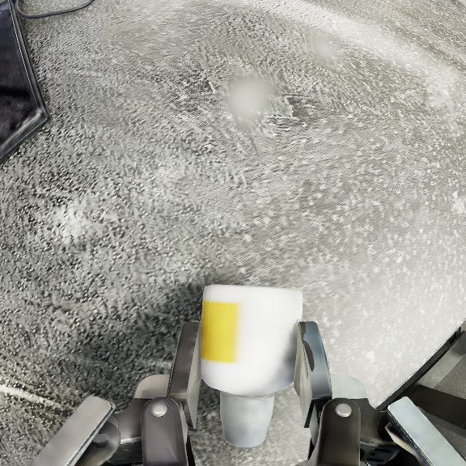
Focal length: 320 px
how much do we shift the wrist sideways to center the fingers on the black power cable
Write numbers in words.
Left: twenty centimetres

How far must the jaws travel forward to reach the level of the black power cable? Write numbers in words.
Twenty-one centimetres

To aim straight at the black power cable, how far up or down in the gripper's own frame should the gripper travel? Write numbers in words.
Up: twenty centimetres

